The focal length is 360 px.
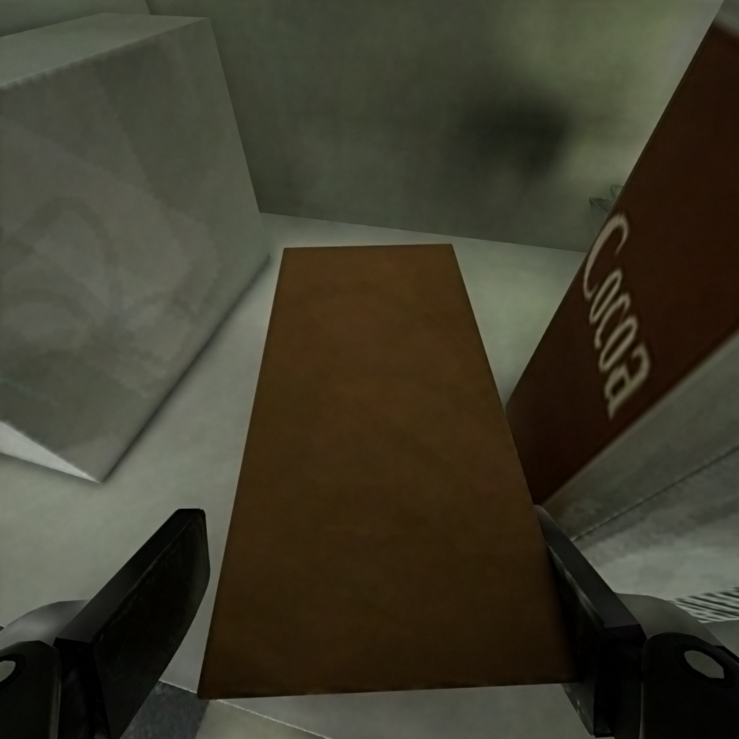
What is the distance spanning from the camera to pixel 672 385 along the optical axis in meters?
0.066

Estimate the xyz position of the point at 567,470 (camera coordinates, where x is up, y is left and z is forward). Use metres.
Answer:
(-0.029, -0.056, 0.102)

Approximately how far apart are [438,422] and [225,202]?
0.616 feet

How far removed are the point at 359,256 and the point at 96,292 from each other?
10.5 cm

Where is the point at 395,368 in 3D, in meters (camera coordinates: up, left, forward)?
(0.000, -0.007, 0.102)

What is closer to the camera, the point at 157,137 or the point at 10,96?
the point at 10,96

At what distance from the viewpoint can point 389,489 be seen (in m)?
0.081

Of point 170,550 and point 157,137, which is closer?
point 170,550

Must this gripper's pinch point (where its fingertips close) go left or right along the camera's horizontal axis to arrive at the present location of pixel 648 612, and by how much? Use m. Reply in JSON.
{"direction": "right", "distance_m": 0.050}

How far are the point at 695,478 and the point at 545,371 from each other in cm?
7.6

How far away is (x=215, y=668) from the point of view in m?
0.062

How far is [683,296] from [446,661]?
79 millimetres

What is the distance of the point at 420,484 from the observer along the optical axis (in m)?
0.081

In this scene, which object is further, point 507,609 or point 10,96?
point 10,96

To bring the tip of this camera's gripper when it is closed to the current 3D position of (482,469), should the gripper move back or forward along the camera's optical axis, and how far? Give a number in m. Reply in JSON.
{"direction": "back", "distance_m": 0.019}

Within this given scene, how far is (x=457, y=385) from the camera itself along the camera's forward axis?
3.86 inches

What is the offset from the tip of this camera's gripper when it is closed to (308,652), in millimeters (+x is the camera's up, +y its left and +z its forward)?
(-7, 8, -40)

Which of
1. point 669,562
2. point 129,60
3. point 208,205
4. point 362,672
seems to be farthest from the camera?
point 208,205

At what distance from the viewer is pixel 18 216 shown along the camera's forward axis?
112mm

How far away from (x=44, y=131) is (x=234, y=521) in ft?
0.447

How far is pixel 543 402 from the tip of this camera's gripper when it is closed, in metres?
0.078

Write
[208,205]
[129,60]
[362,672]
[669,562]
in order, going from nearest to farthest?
[362,672]
[669,562]
[129,60]
[208,205]

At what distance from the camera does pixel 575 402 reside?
0.105 m

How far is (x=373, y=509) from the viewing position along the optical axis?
78 millimetres

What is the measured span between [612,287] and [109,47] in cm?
18.9

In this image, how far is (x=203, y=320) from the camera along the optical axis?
0.209 metres

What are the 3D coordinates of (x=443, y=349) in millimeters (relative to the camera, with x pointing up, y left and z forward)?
(6, -22, 106)
